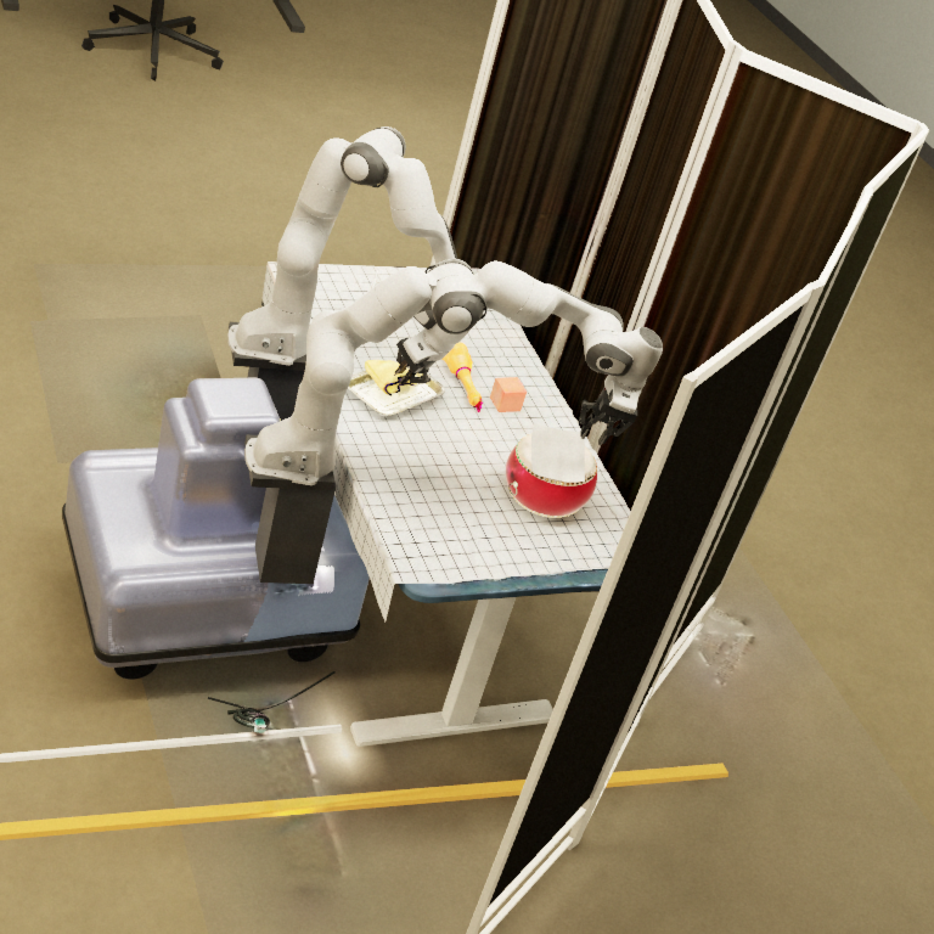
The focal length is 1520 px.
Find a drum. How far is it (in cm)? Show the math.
Position in the image: (570, 499)
Endpoints: (506, 468), (595, 488)
Size in pixels = √((595 − 506)² + (488 − 468)²) = 91 px
Physical size ≈ 23.2 cm
Depth = focal length × physical size ÷ size in pixels = 1520 × 23.2 ÷ 91 = 387.5 cm
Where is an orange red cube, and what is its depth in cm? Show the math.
Position in the image: (504, 401)
Endpoints: (490, 394), (526, 394)
Size in pixels = 526 − 490 = 36 px
Physical size ≈ 10.5 cm
Depth = focal length × physical size ÷ size in pixels = 1520 × 10.5 ÷ 36 = 443.3 cm
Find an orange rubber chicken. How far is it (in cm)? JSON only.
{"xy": [457, 354], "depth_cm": 424.1}
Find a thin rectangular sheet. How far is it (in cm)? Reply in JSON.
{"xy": [552, 460], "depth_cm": 381.5}
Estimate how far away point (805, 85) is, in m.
3.85
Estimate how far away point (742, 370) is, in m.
2.83
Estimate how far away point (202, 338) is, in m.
5.39
